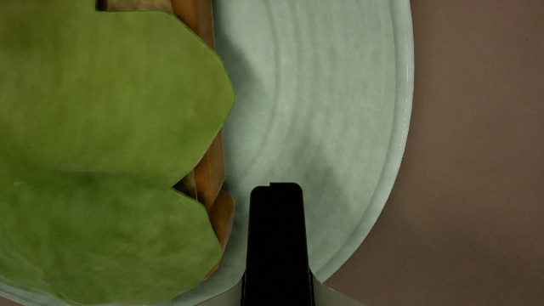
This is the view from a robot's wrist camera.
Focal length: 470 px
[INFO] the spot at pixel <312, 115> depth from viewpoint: 129mm
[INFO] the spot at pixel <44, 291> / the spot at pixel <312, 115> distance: 103mm
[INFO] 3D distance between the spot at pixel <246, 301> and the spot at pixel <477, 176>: 96mm
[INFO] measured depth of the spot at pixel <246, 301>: 69mm
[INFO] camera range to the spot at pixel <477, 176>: 138mm
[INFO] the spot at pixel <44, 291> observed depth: 150mm
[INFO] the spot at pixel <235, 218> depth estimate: 160mm
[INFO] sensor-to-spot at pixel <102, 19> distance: 101mm
